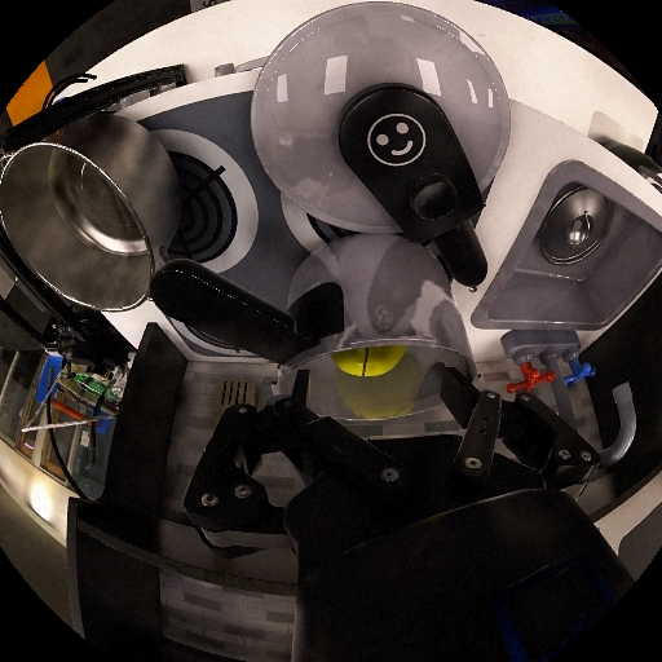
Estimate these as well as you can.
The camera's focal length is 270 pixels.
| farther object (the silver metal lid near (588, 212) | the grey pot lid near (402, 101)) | The silver metal lid |
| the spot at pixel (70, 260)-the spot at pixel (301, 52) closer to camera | The spot at pixel (301, 52) |
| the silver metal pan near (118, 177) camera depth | 0.07 m |
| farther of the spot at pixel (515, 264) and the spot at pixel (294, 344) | The spot at pixel (515, 264) |
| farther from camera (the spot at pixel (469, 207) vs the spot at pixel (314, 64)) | The spot at pixel (469, 207) |
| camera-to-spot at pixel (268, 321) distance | 0.11 m |
